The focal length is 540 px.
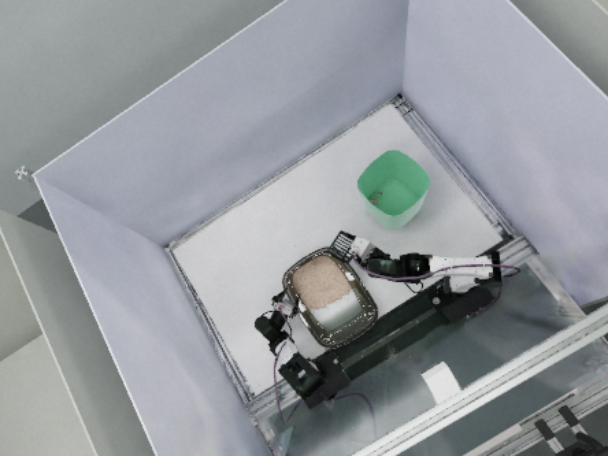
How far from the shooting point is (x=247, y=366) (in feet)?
6.99

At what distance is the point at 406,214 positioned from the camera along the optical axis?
6.515 ft

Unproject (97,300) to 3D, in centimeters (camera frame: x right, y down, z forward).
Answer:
(-53.8, 19.0, 136.0)

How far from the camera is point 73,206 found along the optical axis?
5.176 feet

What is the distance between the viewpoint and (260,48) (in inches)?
60.97

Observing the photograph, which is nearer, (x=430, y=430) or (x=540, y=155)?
(x=430, y=430)

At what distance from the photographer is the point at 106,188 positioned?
5.535 feet

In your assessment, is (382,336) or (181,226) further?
(181,226)

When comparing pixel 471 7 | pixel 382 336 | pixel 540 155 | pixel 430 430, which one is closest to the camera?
pixel 430 430

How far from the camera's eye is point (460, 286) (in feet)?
6.17

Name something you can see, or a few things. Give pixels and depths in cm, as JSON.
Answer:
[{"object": "green waste bin", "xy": [403, 204], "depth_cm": 220.8}, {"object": "dark grey litter box", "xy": [338, 312], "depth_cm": 213.4}]

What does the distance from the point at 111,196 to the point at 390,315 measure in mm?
1117

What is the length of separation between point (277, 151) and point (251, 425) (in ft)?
3.49

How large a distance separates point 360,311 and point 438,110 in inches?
31.77

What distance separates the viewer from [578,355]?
1990 mm

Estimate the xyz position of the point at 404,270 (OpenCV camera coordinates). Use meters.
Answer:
(0.288, 0.125, 1.640)

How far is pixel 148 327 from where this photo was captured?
159.7cm

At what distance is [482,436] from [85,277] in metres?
1.45
